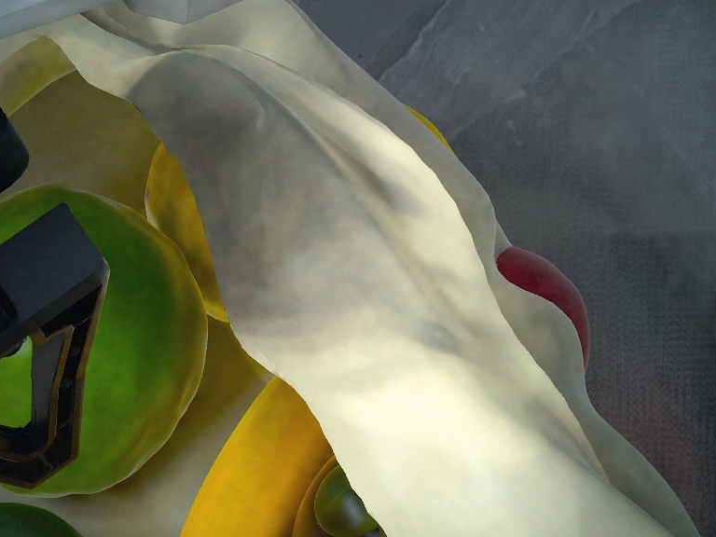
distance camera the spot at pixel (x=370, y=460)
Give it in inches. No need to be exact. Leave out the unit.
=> 33
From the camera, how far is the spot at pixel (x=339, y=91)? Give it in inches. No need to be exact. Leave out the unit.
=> 36
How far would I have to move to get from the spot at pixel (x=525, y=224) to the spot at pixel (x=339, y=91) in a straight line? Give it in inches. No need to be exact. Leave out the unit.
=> 4
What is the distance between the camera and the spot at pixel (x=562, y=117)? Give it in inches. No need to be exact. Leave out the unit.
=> 41
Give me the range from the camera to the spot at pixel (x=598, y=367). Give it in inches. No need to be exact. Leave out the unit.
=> 39
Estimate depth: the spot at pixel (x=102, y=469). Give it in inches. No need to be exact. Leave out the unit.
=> 37
